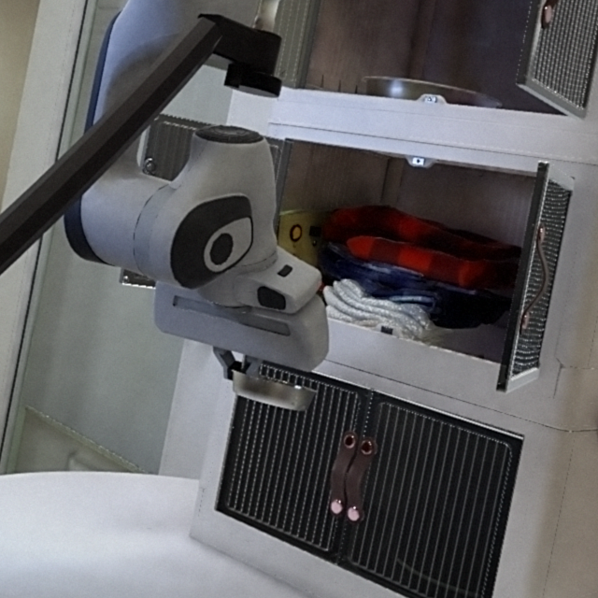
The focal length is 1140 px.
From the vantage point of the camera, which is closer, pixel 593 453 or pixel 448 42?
pixel 593 453

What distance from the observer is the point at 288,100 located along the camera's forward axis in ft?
4.59

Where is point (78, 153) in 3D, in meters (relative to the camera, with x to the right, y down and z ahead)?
(-0.114, -0.075, 0.580)

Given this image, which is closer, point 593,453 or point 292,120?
point 593,453

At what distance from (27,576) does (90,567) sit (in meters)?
0.09

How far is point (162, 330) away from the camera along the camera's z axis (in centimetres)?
126.1

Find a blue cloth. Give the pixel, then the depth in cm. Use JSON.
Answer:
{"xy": [458, 315], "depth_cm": 137.5}

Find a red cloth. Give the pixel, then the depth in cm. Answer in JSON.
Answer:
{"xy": [349, 221], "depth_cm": 142.9}

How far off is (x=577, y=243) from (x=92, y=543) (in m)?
0.66

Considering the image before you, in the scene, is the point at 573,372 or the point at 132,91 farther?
the point at 573,372

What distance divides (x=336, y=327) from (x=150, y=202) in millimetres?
351

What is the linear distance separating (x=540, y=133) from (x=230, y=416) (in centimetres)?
52.5

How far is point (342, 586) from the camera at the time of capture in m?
1.30

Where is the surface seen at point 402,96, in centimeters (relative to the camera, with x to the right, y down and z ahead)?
(12.9, -25.2, 140.9)

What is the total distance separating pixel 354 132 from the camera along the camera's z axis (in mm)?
1330

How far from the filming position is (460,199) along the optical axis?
1.56 metres

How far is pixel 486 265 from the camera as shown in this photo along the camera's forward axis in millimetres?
1329

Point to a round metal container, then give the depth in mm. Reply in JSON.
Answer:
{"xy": [270, 386], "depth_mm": 1197}

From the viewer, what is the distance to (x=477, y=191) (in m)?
1.54

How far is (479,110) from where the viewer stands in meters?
1.23
